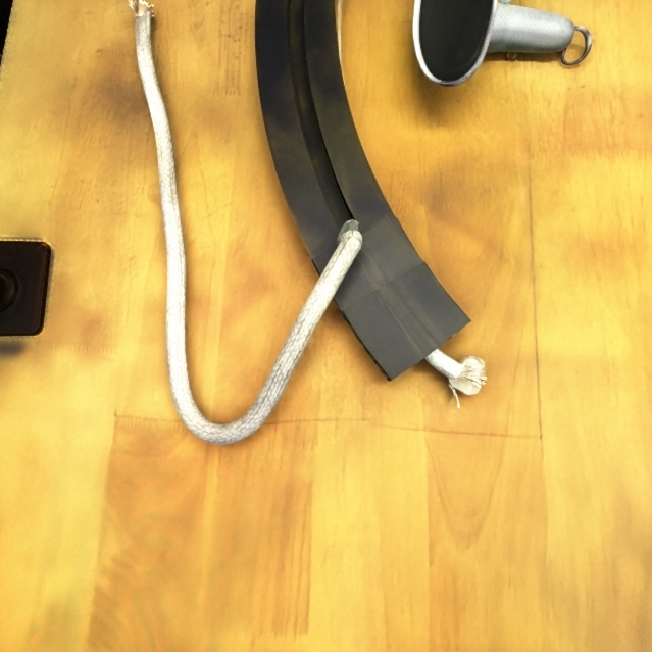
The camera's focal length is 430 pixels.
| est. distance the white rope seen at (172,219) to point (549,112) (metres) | 0.304 |
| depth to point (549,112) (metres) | 0.328 |
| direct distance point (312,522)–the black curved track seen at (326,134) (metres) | 0.276 |
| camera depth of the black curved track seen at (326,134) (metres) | 0.307 |
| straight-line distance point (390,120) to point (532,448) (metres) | 0.266 |
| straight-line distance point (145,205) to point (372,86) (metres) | 0.211 |
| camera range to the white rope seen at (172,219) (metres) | 0.328 |
